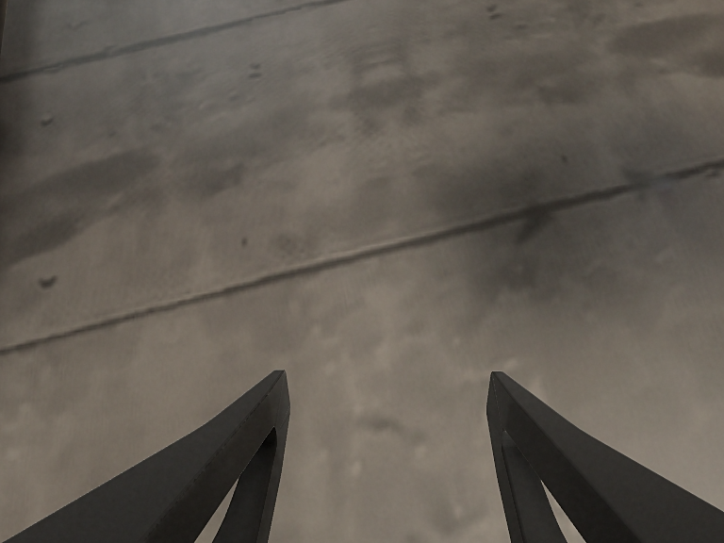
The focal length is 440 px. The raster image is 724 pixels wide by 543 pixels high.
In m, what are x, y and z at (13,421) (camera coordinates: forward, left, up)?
(0.212, 0.169, -0.073)

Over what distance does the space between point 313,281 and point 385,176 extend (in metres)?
0.070

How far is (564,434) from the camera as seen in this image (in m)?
0.076

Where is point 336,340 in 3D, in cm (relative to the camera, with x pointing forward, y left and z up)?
(21.6, 1.3, -3.4)

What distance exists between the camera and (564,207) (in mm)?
231

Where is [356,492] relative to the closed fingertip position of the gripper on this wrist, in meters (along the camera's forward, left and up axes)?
(0.081, 0.009, -0.069)

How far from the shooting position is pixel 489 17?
0.875ft

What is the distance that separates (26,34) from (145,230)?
0.165 metres

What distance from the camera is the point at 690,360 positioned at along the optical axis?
20.7cm

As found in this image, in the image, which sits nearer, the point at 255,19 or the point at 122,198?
the point at 122,198

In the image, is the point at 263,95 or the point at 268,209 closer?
the point at 268,209

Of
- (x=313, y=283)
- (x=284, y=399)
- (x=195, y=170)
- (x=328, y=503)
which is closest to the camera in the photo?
(x=284, y=399)

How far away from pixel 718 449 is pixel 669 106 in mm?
180

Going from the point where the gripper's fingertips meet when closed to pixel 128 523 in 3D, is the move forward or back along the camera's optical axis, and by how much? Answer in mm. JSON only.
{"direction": "back", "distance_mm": 62}

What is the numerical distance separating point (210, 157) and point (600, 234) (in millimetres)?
215

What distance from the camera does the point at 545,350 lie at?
21.1 centimetres

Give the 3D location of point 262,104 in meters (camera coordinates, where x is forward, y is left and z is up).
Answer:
(0.256, 0.058, 0.098)

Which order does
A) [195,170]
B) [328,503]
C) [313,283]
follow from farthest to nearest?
[195,170]
[313,283]
[328,503]

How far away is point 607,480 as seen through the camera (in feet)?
0.203

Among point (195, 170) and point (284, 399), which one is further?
point (195, 170)

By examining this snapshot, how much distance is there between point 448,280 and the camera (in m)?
0.222

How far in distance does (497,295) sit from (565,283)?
0.035 metres

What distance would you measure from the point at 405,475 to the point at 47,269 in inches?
8.39

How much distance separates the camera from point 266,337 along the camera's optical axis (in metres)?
0.218

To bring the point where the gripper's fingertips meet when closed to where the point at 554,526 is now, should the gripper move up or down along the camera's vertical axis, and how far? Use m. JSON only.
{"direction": "down", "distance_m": 0.021}

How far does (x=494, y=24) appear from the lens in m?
0.265

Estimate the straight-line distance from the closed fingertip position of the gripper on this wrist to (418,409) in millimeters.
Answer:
98
